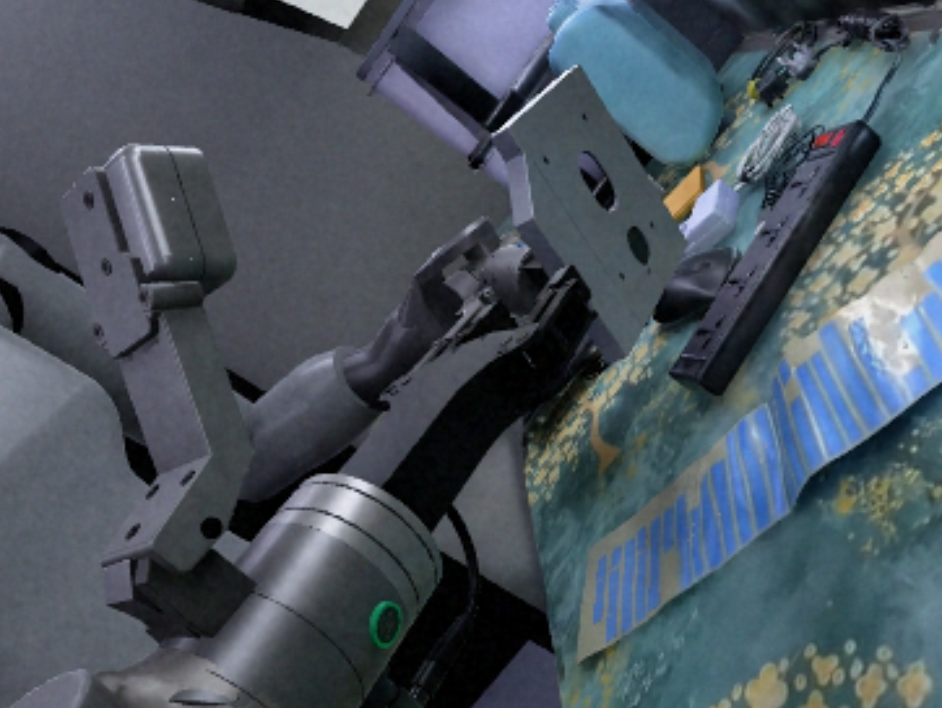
If you measured the black power strip at (x=847, y=162) with a tape, what would you get along its longest side?
Answer: Tip to tip, the black power strip at (x=847, y=162) measures about 235 mm.
How far away does the black power strip at (x=847, y=162) sit from the point where this was shot?
Answer: The black power strip at (x=847, y=162) appears at a camera distance of 615 mm.
